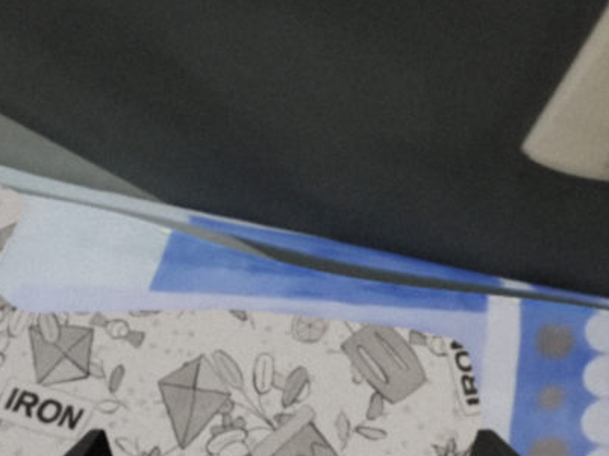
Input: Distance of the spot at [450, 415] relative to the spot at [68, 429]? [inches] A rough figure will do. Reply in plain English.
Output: Close to 10 in.
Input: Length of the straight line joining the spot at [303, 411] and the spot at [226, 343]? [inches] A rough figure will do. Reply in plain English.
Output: approx 3 in
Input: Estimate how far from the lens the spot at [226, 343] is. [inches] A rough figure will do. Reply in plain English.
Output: It's roughly 13 in from the lens.
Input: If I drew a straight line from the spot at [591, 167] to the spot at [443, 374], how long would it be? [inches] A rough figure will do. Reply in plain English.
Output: ~6 in
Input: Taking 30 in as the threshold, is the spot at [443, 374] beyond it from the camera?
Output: nope
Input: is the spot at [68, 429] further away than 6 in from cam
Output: yep
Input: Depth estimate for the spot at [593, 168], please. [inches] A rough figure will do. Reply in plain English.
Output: About 10 in.
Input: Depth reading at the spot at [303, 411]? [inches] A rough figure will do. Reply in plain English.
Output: Roughly 12 in.
